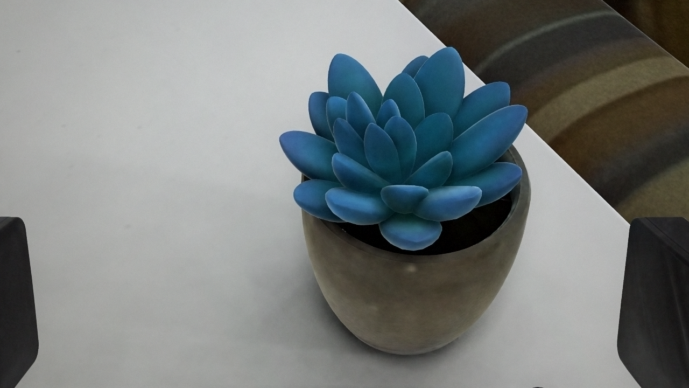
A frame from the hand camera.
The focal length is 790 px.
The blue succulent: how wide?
0.059 m
